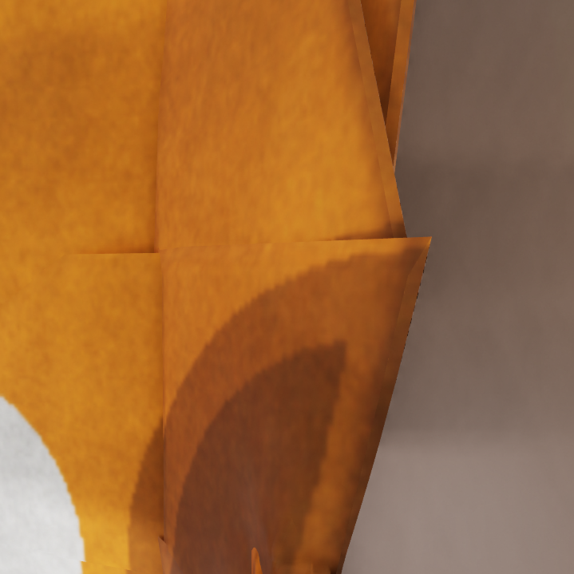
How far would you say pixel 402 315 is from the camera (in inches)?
4.00

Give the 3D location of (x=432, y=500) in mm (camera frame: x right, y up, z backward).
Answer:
(46, -68, -193)

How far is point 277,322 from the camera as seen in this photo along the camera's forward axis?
0.399ft

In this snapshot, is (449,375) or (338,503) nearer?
(338,503)

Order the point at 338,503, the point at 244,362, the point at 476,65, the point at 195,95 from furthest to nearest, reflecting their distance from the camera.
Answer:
the point at 476,65 → the point at 195,95 → the point at 244,362 → the point at 338,503

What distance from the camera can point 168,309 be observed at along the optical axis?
150 millimetres

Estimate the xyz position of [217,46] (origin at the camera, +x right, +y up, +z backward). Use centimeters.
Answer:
(-1.6, 5.2, -14.3)

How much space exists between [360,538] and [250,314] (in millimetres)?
105

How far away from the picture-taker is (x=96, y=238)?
160 millimetres

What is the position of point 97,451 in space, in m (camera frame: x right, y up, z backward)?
(-0.051, -0.044, -0.160)

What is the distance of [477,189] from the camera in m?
0.186

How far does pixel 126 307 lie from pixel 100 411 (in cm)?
2.9

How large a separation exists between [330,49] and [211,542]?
10.3 cm

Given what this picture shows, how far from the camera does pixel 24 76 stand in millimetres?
159

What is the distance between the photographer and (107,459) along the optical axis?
6.27 inches

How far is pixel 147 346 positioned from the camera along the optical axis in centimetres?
15.5

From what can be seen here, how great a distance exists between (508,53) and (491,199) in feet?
0.127

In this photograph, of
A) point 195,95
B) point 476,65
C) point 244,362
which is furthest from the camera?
point 476,65

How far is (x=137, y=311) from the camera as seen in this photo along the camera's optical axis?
155 millimetres

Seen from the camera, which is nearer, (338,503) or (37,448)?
(338,503)

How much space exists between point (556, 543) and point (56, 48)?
0.672 feet

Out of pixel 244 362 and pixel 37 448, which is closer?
pixel 244 362
